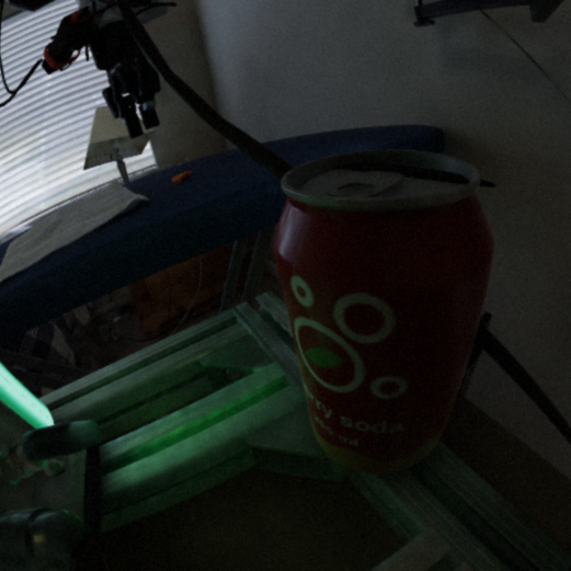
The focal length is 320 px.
Query: Please identify which of the spot at pixel x=148, y=560 and the spot at pixel x=434, y=78 is nearest the camera. Reply in plain English.
Result: The spot at pixel x=148, y=560, I think.
Query: How far from the red soda can near x=350, y=272 is the white cloth near x=79, y=217? Reply in plain English.
Result: That's roughly 18.3 inches.
Query: Do you think the white cloth near x=79, y=217 or the red soda can near x=350, y=272 is closer to the camera? Reply in plain English.
Result: The red soda can.
Query: which is deeper the spot at pixel x=138, y=421 or the spot at pixel x=290, y=88
Reply in plain English.
Result: the spot at pixel x=290, y=88
Query: checking depth order, the spot at pixel x=59, y=360 or the spot at pixel x=186, y=543 nearer the camera? Reply in plain English.
Result: The spot at pixel x=186, y=543 is the nearer one.
Query: How far does the spot at pixel x=434, y=354 lie from the point of view of this shot? Reply in plain English.
Result: The depth is 2.8 inches.
Query: Please determine how far apart the spot at pixel x=186, y=543 and the spot at pixel x=290, y=88 are. Reply in plain English.
Result: About 47.5 inches, straight-line.
Query: Taking depth into account, what's the distance between the spot at pixel x=138, y=421 and the spot at pixel x=434, y=354? Reply in plain English.
Result: ~8.3 inches
